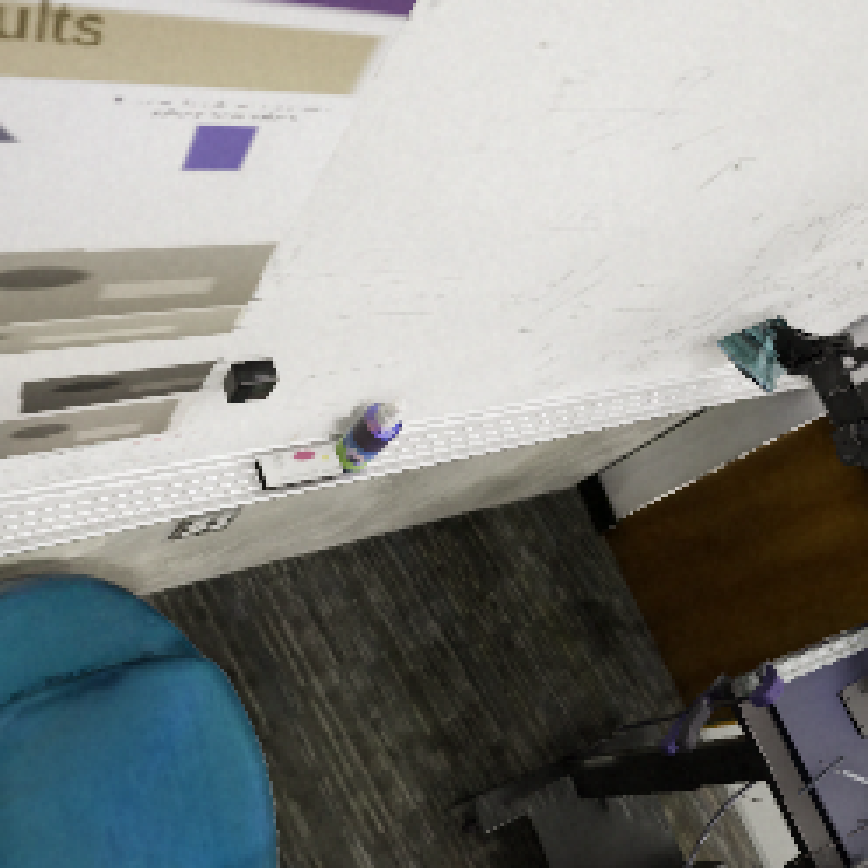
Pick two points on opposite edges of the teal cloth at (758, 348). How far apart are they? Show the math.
Real size: about 11.9 cm
Edge pixels: (749, 326), (776, 388)
Size in pixels = sqrt((776 - 749)^2 + (388 - 326)^2) = 68 px
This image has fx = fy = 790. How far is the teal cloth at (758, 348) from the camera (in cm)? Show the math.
Distance = focal length * real size / size in pixels = 790 * 11.9 / 68 = 138.2 cm
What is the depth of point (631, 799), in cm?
188.1
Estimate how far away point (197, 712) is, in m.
1.334
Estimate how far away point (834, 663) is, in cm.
125.6
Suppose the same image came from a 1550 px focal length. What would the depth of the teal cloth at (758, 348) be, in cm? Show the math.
Distance = focal length * real size / size in pixels = 1550 * 11.9 / 68 = 271.2 cm
